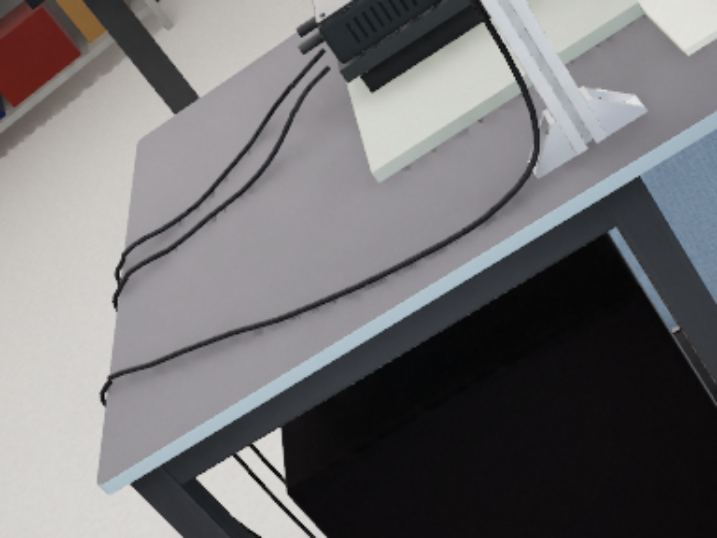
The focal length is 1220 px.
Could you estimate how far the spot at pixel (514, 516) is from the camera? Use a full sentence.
Along the camera's viewing axis, the spot at pixel (514, 516) is 93.7 centimetres out.

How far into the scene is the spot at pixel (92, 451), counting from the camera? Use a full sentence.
The camera is separated from the spot at pixel (92, 451) by 226.2 centimetres.

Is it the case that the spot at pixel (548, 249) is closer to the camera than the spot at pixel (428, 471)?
yes

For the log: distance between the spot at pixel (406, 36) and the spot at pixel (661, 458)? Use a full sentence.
The spot at pixel (661, 458) lies at a distance from the spot at pixel (406, 36) of about 36.8 centimetres.

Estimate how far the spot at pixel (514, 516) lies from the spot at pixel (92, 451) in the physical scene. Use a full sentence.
A string stretched from the spot at pixel (92, 451) to the spot at pixel (514, 516) would measure 146.9 centimetres.

